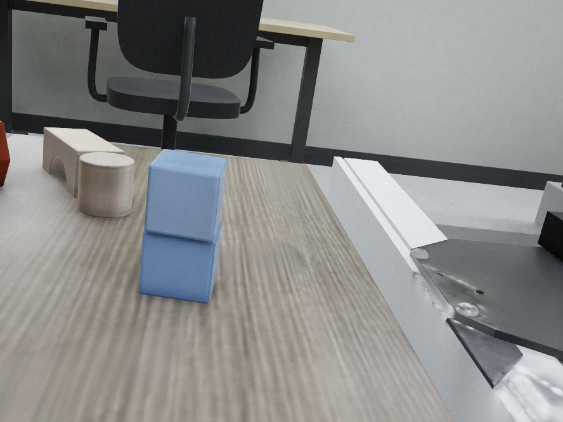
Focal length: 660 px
Width of the short wooden cylinder please. In centimeters, please.

2.9

Looking at the blue block at (x=198, y=199), how wide is it? In centimeters, please.

3.1

Estimate depth: the short wooden cylinder. In centimeters, please.

34.4

From where this photo was taken, how far away is the blue block at (x=198, y=199)? In centimeters, please.

25.3

